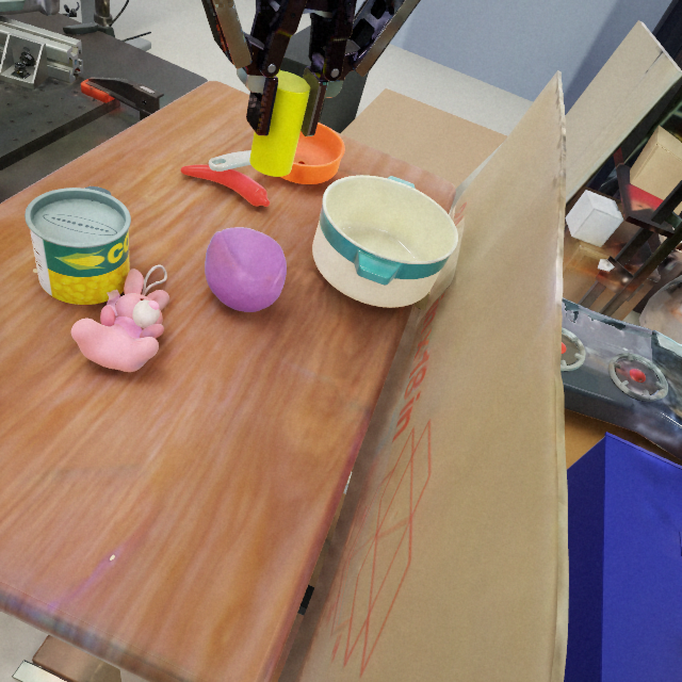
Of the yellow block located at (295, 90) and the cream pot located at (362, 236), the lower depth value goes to the yellow block.
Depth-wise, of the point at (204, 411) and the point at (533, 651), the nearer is the point at (533, 651).
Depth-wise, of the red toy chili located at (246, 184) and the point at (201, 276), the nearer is the point at (201, 276).
